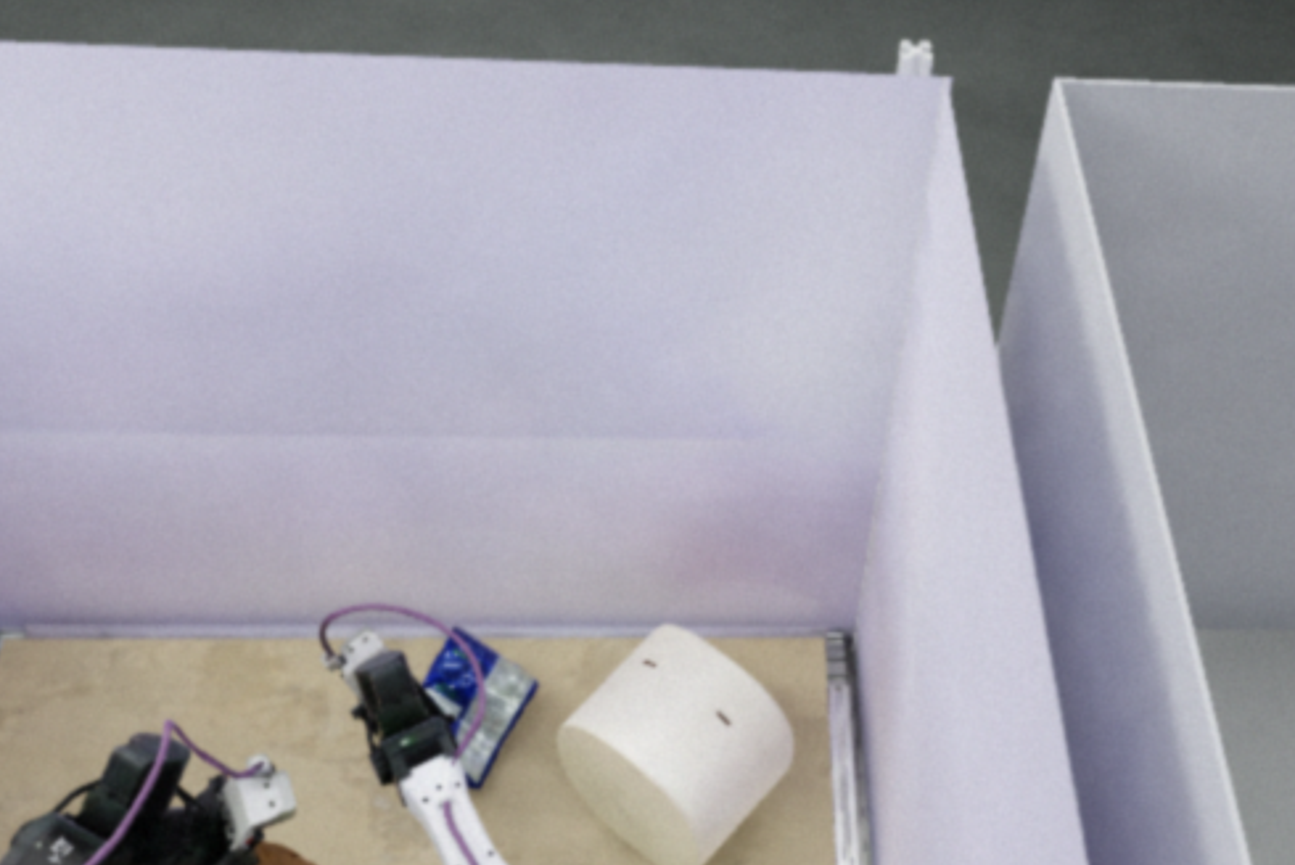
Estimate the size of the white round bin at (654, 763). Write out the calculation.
True size ≈ 23.0 cm
Edge pixels: (607, 679), (745, 817)
Size in pixels = sqrt((745 - 607)^2 + (817 - 679)^2) = 195 px
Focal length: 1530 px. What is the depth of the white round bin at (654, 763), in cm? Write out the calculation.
Distance = focal length * true size / size in pixels = 1530 * 23.0 / 195 = 180.5 cm
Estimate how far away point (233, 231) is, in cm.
160.9
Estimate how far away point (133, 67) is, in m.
1.464
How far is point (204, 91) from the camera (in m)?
1.486
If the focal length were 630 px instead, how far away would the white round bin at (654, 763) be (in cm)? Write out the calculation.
Distance = focal length * true size / size in pixels = 630 * 23.0 / 195 = 74.3 cm
